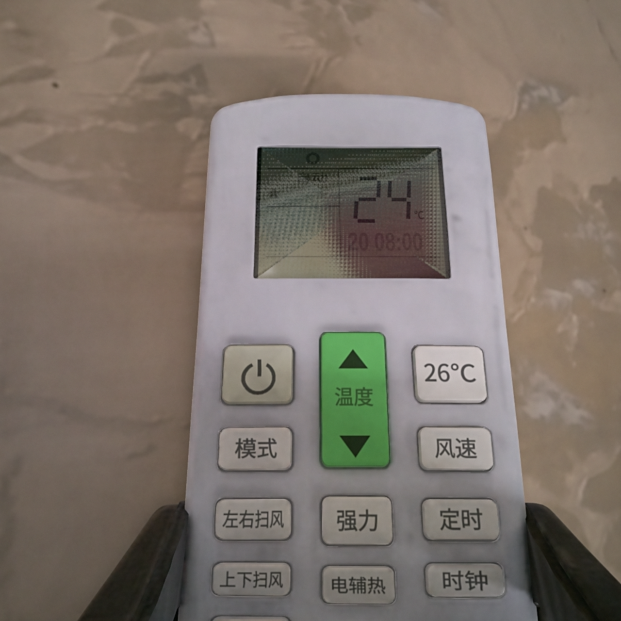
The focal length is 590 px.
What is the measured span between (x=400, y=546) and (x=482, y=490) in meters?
0.016

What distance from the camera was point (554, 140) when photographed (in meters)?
0.192

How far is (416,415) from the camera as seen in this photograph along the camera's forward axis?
0.096 metres

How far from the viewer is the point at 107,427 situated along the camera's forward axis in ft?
0.458

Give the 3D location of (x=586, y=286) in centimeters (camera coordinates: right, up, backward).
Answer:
(8.3, 0.7, -17.9)

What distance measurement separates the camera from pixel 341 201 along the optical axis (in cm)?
10.9

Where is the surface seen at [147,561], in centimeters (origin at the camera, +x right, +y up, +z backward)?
(-2.2, -3.5, -8.2)

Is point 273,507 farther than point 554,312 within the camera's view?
No

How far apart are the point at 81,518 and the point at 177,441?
0.087ft

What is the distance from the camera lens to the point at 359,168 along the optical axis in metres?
0.111

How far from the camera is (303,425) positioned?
3.75 inches

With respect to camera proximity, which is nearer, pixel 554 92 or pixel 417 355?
pixel 417 355

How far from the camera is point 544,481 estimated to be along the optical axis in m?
0.160

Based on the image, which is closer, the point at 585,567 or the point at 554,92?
the point at 585,567

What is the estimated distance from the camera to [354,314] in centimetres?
10.2

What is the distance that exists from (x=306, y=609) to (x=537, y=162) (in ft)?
0.505
